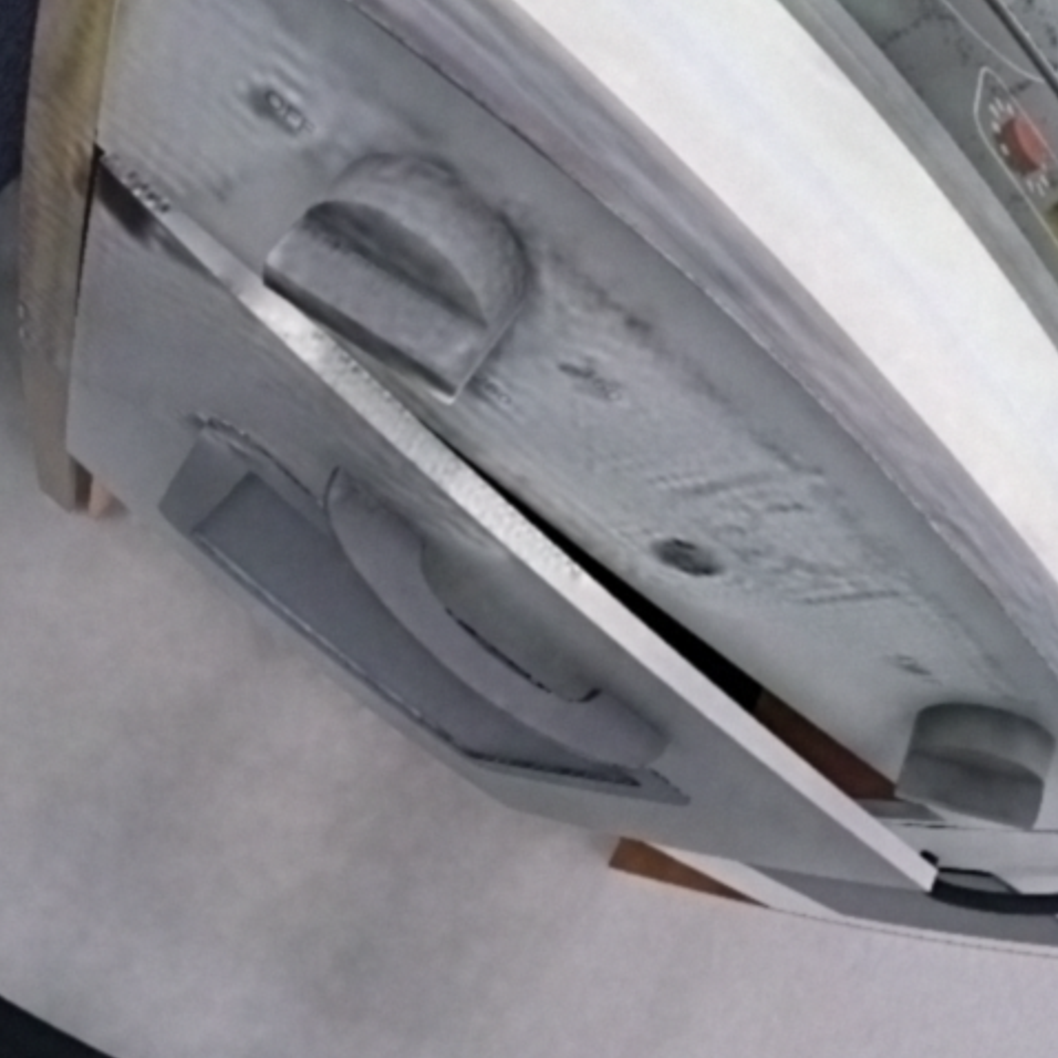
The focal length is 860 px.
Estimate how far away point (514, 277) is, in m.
0.139
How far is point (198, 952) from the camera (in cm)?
57.4
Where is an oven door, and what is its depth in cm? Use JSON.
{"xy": [244, 499], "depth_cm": 29.2}
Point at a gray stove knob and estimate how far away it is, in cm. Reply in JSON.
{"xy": [395, 253], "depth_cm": 13.1}
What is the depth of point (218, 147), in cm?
14.9
